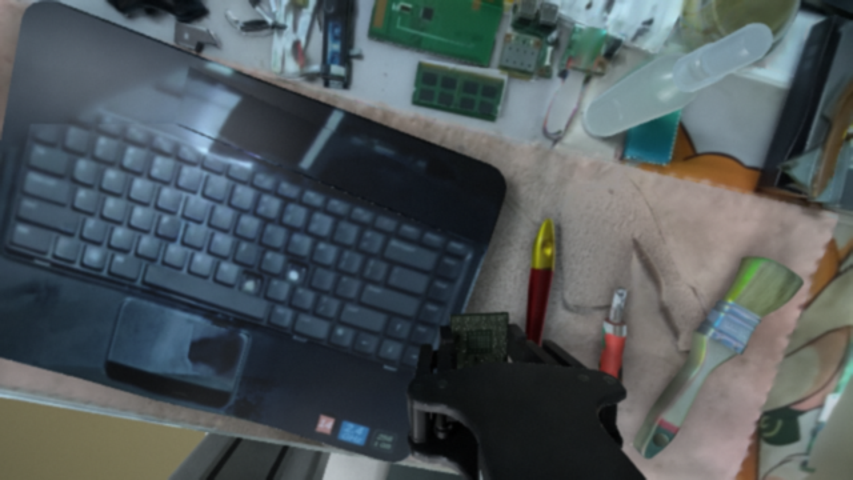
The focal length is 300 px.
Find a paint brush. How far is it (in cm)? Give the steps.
Position in the image: (741, 311)
Edge pixels: (638, 429), (779, 263)
Size in pixels = sqrt((779 - 638)^2 + (429 - 263)^2) = 218 px
True size: about 18.2 cm
Depth = focal length * true size / size in pixels = 300 * 18.2 / 218 = 25.0 cm
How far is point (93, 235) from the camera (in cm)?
20.9
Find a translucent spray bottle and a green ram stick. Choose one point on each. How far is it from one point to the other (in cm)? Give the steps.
Translucent spray bottle: at (612, 114), depth: about 20.8 cm
Green ram stick: at (487, 84), depth: about 22.9 cm
Offset in the image plane: about 9.0 cm
Depth offset = 22.9 - 20.8 = 2.1 cm
Total distance = sqrt(offset in the image plane^2 + depth offset^2) = sqrt(9.0^2 + 2.1^2) = 9.2 cm
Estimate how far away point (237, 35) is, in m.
0.221
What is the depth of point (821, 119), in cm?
23.0
